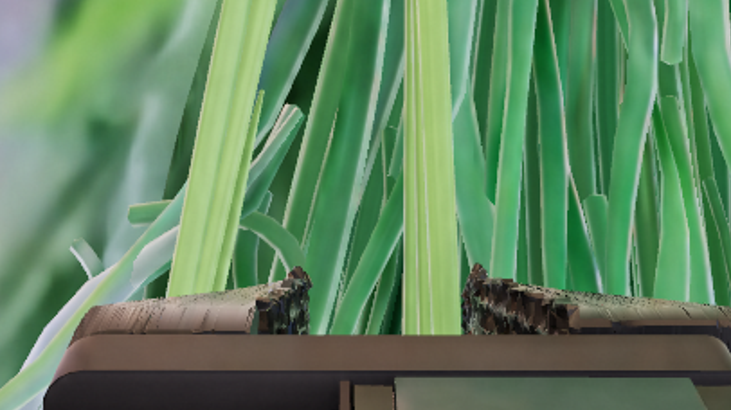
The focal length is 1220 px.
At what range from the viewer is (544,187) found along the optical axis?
24.6 cm

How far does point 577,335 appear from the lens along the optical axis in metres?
0.129

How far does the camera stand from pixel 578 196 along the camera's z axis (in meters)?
0.259

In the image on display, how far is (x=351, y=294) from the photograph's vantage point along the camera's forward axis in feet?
0.839

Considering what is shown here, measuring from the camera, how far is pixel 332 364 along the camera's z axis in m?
0.123

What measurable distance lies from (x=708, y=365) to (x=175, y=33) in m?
0.263

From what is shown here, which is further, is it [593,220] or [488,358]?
[593,220]

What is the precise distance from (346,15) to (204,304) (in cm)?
14.7

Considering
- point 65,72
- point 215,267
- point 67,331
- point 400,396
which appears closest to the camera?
point 400,396

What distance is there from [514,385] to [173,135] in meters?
0.253

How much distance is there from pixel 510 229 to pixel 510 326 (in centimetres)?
8.0

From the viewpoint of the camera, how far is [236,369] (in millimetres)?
121

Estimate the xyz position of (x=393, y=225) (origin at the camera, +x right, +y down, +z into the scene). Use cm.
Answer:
(0.6, 0.4, 25.5)

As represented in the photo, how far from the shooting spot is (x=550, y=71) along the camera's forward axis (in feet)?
0.820

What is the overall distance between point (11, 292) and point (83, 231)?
26 mm

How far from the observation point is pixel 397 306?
26.3 cm

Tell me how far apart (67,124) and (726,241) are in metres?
0.188

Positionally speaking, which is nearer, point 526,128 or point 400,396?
point 400,396

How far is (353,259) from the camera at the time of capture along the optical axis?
27.5cm

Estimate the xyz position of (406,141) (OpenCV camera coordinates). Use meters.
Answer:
(0.008, -0.012, 0.230)

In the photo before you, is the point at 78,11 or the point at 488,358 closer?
the point at 488,358

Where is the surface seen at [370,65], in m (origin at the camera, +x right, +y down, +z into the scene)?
(0.001, -0.029, 0.251)

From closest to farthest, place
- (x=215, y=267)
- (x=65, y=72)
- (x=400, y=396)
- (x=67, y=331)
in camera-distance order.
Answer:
(x=400, y=396), (x=215, y=267), (x=67, y=331), (x=65, y=72)
